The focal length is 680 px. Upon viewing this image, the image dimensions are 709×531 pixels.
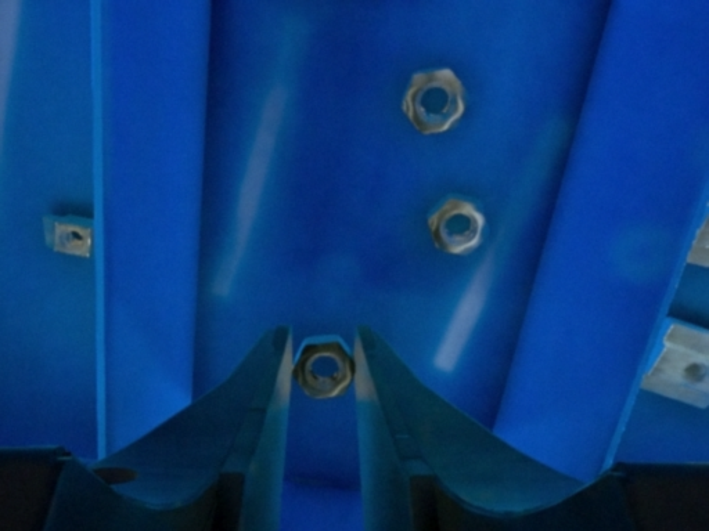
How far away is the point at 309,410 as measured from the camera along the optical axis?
0.587 feet

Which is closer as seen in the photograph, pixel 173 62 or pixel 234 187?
pixel 173 62

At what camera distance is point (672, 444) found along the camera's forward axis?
0.588 feet

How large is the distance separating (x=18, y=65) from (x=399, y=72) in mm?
81

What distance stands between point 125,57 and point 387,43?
6.2 centimetres

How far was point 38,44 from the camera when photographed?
14.4 cm

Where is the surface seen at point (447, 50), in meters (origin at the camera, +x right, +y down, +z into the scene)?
(0.019, -0.045, 0.141)

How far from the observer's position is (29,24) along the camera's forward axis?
142 millimetres

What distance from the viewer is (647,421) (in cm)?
17.6

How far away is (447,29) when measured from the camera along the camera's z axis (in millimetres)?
139

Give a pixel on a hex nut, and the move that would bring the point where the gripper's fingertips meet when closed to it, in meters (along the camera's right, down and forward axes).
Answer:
(315, 380), offset (-0.003, 0.013, 0.008)

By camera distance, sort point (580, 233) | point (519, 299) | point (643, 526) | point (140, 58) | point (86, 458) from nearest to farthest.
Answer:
point (643, 526), point (140, 58), point (580, 233), point (519, 299), point (86, 458)

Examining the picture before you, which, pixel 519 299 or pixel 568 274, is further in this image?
pixel 519 299

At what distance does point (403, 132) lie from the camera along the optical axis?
14.8 centimetres

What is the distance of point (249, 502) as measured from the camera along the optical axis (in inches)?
2.92

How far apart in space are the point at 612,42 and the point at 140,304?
4.03 inches

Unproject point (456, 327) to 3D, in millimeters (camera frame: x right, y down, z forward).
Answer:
(25, 15, 167)

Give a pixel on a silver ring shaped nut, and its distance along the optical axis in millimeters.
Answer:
(441, 235), 152 millimeters

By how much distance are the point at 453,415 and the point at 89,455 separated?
13.3 cm
